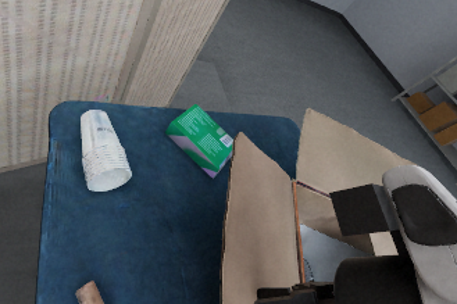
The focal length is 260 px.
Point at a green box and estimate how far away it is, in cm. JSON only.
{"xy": [199, 132], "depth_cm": 59.5}
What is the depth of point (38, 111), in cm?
83.1
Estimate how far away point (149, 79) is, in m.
1.093
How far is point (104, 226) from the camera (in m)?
0.440
